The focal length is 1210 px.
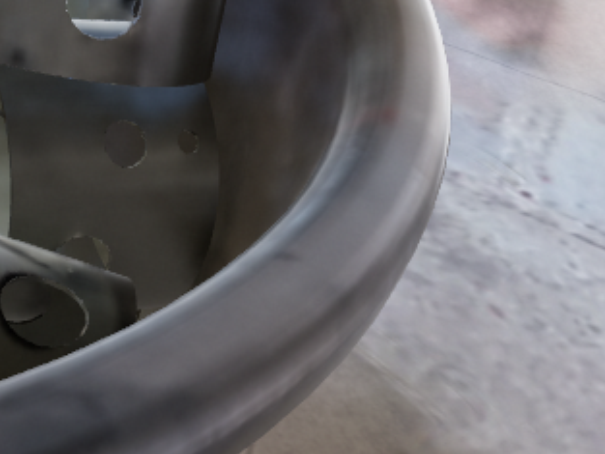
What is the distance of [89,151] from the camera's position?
0.368 metres

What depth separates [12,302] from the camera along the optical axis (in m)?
0.376

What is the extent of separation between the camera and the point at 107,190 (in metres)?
0.372

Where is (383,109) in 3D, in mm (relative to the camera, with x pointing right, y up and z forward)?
(19, 28, 287)

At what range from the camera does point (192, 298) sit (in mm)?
216

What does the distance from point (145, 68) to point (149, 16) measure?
16 mm

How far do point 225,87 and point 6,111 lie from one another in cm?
8.8

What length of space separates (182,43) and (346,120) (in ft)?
0.336

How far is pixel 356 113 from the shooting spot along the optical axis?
0.946 feet

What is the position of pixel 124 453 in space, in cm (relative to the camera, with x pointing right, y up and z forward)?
(-2.7, -3.4, 18.4)

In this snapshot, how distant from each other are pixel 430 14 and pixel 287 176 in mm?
60

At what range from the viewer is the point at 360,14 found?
33.0 cm

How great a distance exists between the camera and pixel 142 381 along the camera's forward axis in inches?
7.60

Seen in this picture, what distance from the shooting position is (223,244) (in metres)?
0.395

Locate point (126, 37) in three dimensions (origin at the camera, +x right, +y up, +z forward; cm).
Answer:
(-5.2, 5.6, 35.8)

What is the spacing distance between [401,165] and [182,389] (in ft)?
0.307

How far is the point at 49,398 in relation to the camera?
184 mm
